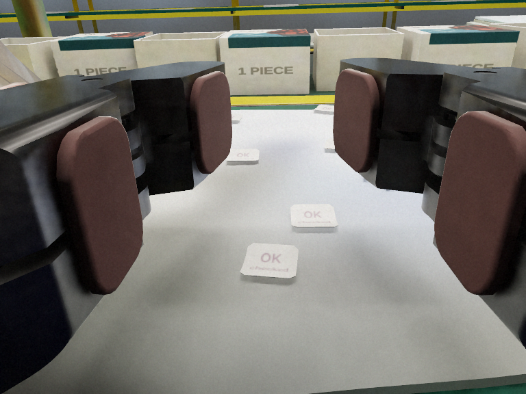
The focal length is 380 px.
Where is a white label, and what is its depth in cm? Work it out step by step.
Pixel: (316, 217)
Opposite edges: (291, 216), (334, 215)
Size in the image = √((334 - 291)² + (216 - 215)²) = 43 px
Actual size ≈ 2.0 cm
Distance = focal length · actual size / size in the image = 380 · 2.0 / 43 = 17.7 cm
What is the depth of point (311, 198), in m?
0.197
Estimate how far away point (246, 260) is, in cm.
15.0
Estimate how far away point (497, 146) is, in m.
0.058
